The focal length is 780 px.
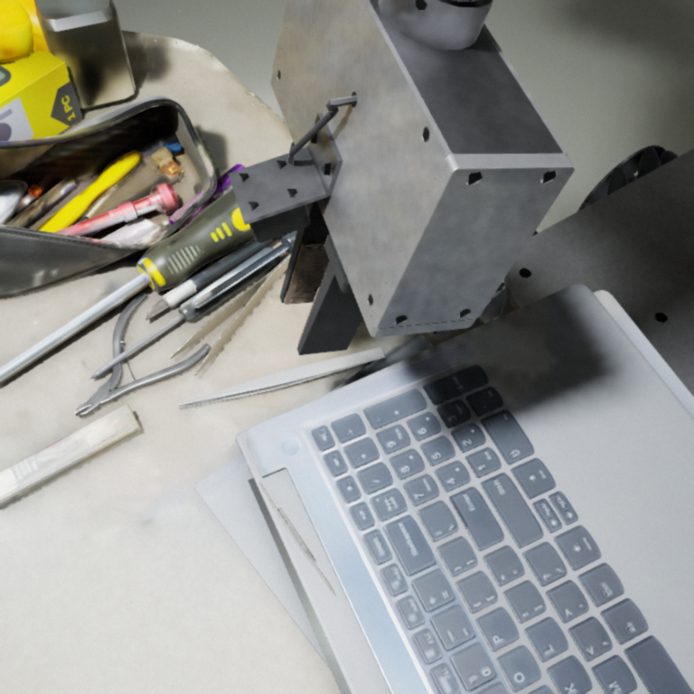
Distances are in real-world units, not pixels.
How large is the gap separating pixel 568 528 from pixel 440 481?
0.067m

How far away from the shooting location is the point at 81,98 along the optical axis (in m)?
0.545

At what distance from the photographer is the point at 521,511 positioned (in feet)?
1.273

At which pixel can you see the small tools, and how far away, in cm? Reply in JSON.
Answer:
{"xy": [62, 187], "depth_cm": 50.4}

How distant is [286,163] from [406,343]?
6.84 inches

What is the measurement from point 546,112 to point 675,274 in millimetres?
656

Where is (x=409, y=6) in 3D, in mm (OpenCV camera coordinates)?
(20, -109, 247)

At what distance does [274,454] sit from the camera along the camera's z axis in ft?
1.310

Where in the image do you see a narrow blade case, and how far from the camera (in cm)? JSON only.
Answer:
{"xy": [31, 475], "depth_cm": 39.9}

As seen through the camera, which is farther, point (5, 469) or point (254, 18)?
point (254, 18)

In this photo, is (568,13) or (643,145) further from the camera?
(568,13)

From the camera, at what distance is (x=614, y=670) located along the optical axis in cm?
34.9

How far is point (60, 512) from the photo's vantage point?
1.306 feet

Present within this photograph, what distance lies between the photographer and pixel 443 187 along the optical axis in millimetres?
226

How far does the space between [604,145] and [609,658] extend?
3.726 ft

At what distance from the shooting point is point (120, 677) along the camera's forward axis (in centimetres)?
35.7

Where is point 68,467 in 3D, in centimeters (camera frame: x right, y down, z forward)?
(-14.6, 6.3, 40.5)

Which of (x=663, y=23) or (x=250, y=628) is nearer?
(x=250, y=628)

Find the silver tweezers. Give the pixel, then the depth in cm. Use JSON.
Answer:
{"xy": [286, 376], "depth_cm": 43.9}

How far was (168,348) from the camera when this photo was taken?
454mm

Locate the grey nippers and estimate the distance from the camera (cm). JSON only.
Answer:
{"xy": [96, 400], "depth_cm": 42.8}
